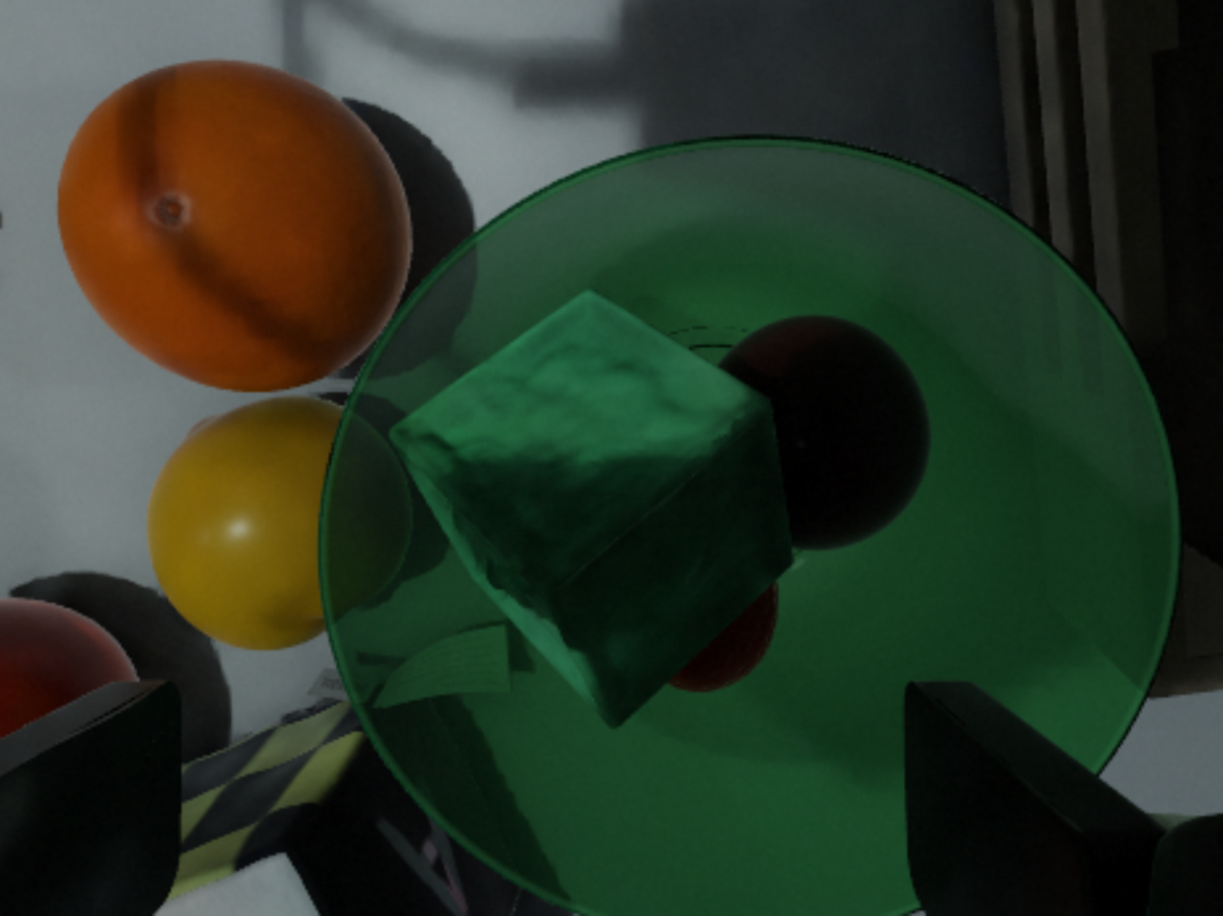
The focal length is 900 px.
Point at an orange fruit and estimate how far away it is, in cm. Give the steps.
Pixel: (256, 282)
Edge pixels: (121, 338), (349, 109)
Size in the image = √((349 − 121)² + (338 − 109)²) = 323 px
Actual size ≈ 6.5 cm
Depth = focal length × actual size / size in the image = 900 × 6.5 / 323 = 18.1 cm
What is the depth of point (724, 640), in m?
0.201
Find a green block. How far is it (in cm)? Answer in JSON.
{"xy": [643, 540], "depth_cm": 16.1}
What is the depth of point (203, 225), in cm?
16.5
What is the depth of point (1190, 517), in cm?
23.6
